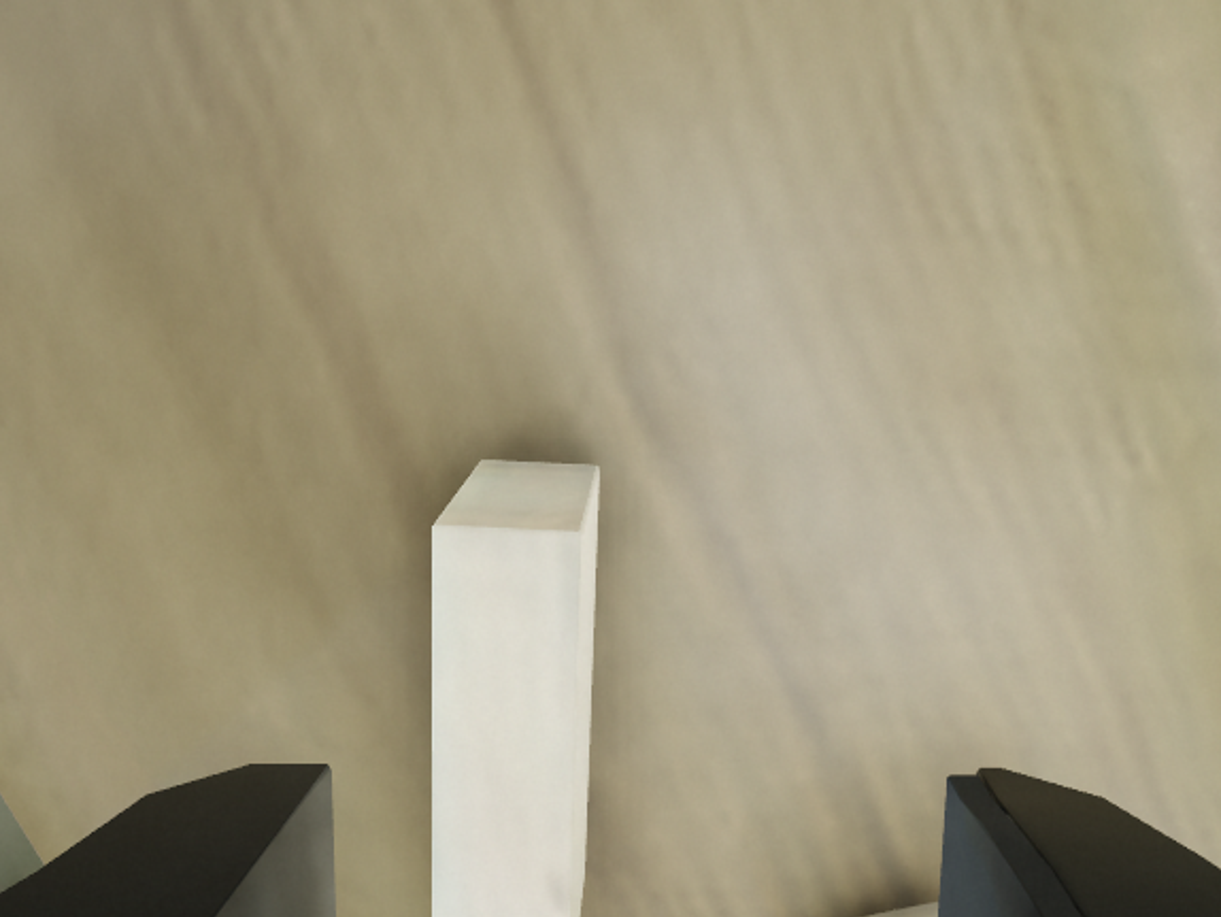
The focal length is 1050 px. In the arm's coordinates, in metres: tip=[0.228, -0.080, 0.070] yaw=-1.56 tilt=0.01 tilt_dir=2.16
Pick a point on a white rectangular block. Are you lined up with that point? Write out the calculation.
White rectangular block: pixel (524, 713)
Spot straight below the gripper: (645, 651)
Gap right in the picture ≈ -0.012 m
Gap up in the picture ≈ 0.006 m (measured in the arm's xy plane; from this camera angle, the point appears below the landing spot)
Picture right, in the arm's axes = (cos(yaw), sin(yaw)) = (cos(-1.56), sin(-1.56)) = (0.011, -1.000)
Picture up, in the arm's axes = (-sin(yaw), cos(yaw)) = (1.000, 0.011)
Move = gap right * picture right + gap up * picture up = -0.012 * (0.011, -1.000) + 0.006 * (1.000, 0.011) = (0.006, 0.012) m
Target = tip + move = (0.228, -0.080) + (0.006, 0.012) = (0.234, -0.068) m
Length of the move = sqrt(0.006^2 + 0.012^2) = 0.013 m
Lined up (within 0.02 m)? 0.013 < 0.02, so yes
